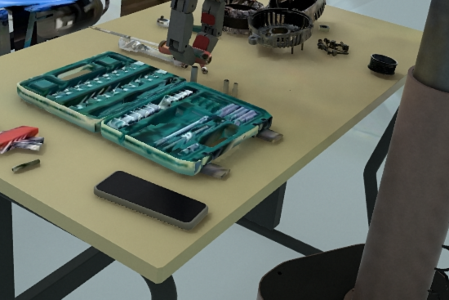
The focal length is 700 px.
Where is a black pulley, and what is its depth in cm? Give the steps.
Position in the image: (379, 61)
Opposite edges: (369, 60), (395, 68)
Size in pixels = sqrt((395 - 369)^2 + (68 - 60)^2) = 27 px
Physical size ≈ 5.5 cm
Distance = focal length * physical size / size in pixels = 700 * 5.5 / 27 = 142.6 cm
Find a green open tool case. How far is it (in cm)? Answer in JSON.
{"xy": [74, 100], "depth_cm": 121.8}
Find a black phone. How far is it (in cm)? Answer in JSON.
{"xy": [124, 194], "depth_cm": 99.0}
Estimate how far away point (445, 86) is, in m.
1.289
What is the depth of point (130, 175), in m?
1.035
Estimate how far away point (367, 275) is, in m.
1.526
